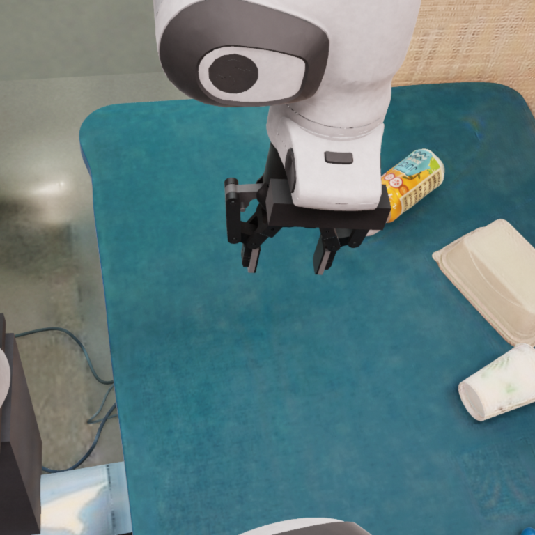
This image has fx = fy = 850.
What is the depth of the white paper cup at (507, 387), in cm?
101.3
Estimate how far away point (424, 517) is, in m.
0.964
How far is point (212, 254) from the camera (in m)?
1.132
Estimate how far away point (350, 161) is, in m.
0.620
